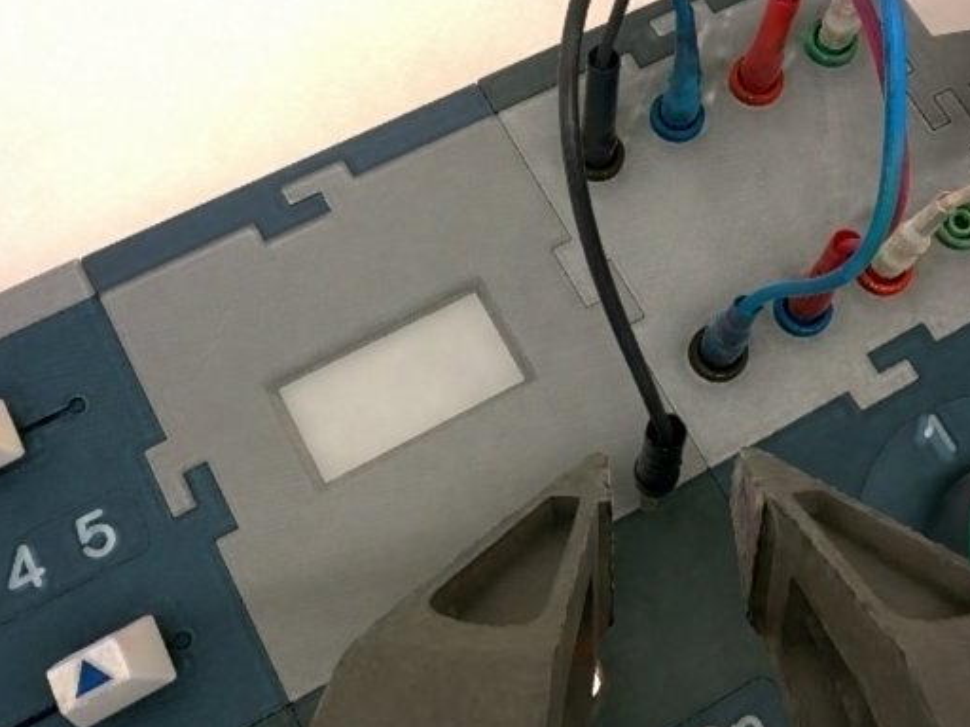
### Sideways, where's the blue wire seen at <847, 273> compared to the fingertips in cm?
right 2.9 centimetres

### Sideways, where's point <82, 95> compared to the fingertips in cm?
left 18.8 centimetres

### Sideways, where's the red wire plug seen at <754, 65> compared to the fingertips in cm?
right 2.6 centimetres

